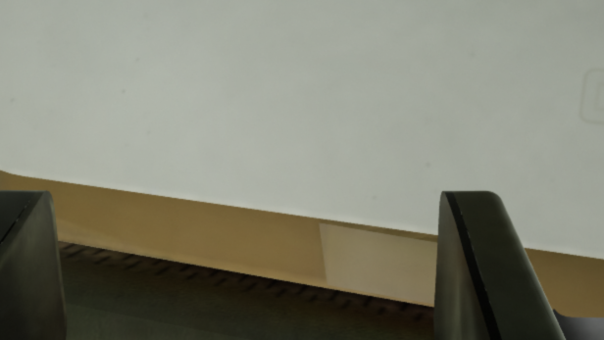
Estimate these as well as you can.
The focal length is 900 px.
the surface at x=332, y=301 distance to camera = 17.7 in
the surface at x=273, y=109 observed depth = 12.7 in
line length the surface at x=316, y=294 to the surface at x=175, y=83 = 6.5 in
the surface at x=175, y=83 observed depth = 13.1 in
